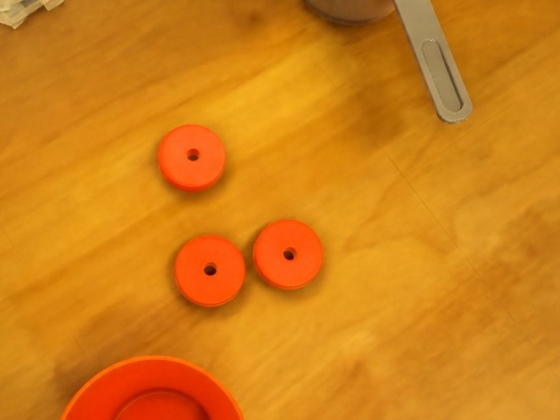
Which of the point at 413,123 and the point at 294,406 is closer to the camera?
the point at 294,406

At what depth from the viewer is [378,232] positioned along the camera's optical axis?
388mm

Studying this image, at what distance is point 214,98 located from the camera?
1.301 feet

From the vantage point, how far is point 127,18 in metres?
0.403

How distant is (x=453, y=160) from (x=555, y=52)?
0.103 meters

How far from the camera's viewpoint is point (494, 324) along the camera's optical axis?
15.05 inches

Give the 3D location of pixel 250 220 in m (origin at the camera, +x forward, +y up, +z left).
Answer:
(0.380, -0.006, 0.016)

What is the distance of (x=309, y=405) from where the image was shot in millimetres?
357

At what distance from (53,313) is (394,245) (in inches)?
7.42

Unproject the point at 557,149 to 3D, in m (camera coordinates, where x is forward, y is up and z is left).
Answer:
(0.417, 0.036, -0.166)

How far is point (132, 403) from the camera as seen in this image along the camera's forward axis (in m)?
0.343

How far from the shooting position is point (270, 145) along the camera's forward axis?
39.3 centimetres

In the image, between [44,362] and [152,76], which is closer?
[44,362]

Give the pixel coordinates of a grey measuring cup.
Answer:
(423, 20)

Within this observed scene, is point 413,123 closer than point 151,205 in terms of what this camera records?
No

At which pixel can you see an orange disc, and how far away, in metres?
[228, 254], 0.363 metres

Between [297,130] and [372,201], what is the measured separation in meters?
0.059

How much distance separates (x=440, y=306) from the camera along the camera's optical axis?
0.381 meters

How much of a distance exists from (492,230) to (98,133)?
231 millimetres
